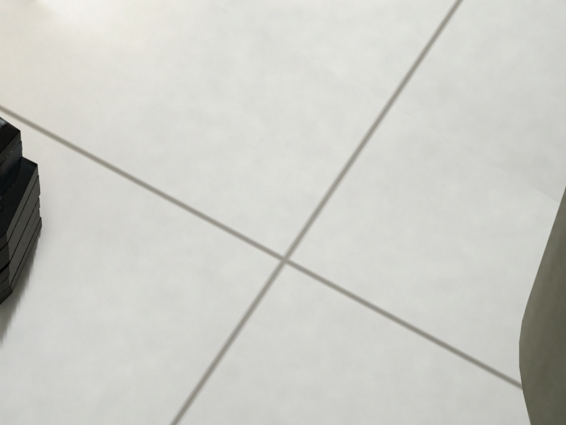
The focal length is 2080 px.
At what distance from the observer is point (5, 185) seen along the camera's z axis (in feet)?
3.62

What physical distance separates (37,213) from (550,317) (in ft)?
2.47

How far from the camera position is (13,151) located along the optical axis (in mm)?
1098

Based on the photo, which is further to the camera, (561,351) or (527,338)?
(527,338)

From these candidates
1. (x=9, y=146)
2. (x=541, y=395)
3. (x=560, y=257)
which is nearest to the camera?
(x=560, y=257)

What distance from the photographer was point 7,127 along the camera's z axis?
109.2 centimetres

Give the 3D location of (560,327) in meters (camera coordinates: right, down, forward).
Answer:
(0.055, 0.023, 0.413)

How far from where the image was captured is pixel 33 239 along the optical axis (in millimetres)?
1155

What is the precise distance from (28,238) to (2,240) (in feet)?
0.17

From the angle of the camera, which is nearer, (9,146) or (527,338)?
(527,338)

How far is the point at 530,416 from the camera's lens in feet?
1.46

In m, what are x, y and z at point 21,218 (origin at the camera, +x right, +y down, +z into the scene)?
(-0.140, 0.003, 1.112)

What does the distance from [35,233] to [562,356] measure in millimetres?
764

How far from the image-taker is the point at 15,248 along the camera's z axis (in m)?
1.12

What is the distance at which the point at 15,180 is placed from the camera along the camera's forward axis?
43.53 inches

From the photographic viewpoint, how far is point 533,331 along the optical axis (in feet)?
1.43

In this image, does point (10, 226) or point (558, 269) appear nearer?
point (558, 269)

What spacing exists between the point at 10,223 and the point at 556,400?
2.283 feet

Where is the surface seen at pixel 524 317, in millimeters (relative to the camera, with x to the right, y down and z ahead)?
(52, 23, 451)

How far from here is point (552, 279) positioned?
0.41 meters

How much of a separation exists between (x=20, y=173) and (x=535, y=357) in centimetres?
70.3

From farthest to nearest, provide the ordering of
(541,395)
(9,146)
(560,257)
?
(9,146) → (541,395) → (560,257)
